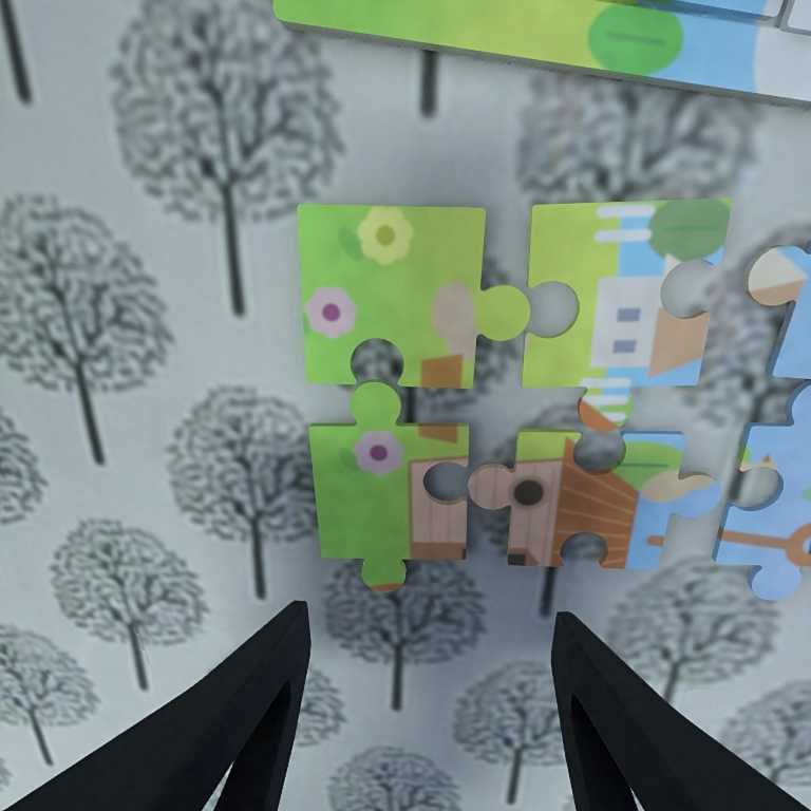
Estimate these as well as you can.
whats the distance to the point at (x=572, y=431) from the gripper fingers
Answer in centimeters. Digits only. 5.9
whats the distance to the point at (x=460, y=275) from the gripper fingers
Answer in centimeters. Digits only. 7.8
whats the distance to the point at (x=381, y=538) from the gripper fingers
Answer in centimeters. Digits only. 3.8
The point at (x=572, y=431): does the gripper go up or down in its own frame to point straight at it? up
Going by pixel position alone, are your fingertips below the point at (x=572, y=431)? yes
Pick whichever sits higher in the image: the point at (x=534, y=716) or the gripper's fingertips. the gripper's fingertips
